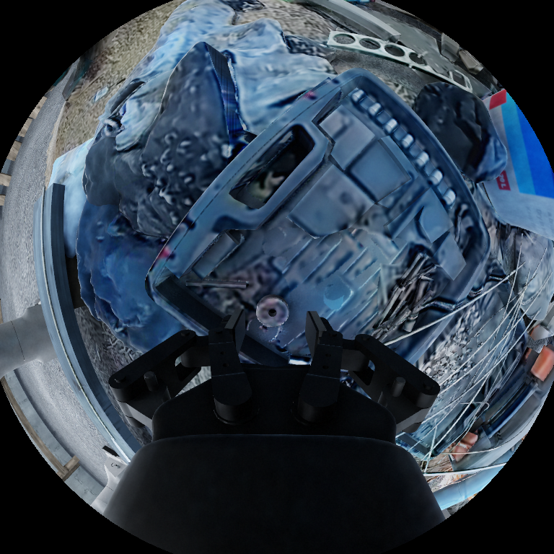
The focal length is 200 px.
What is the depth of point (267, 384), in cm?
7.0
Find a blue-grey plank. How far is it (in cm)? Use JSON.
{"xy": [67, 308], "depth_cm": 20.7}
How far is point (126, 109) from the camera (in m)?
0.133
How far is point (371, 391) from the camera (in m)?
0.085
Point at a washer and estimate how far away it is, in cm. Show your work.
Position in the image: (273, 304)
Edges: (272, 294), (272, 327)
Size in pixels = 327 - 294 = 33 px
Actual size ≈ 3.3 cm
Depth = focal length · actual size / size in pixels = 200 · 3.3 / 33 = 20.0 cm
